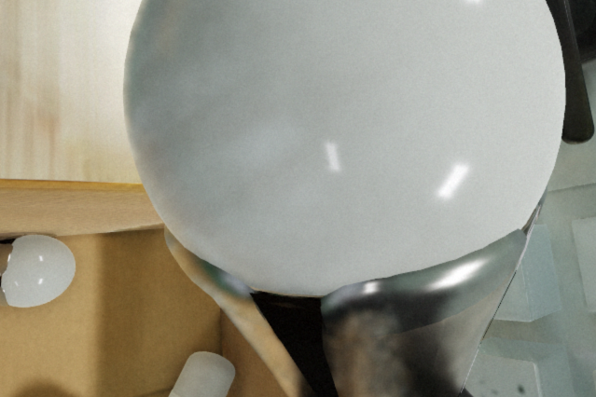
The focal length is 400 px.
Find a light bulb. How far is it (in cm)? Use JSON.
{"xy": [341, 207], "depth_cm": 3.5}
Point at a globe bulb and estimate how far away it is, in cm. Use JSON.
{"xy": [25, 257], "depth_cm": 30.8}
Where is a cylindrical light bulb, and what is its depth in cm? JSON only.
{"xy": [202, 370], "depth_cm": 37.9}
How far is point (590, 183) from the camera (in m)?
0.381
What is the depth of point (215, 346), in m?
0.433
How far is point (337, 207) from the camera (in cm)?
3.5
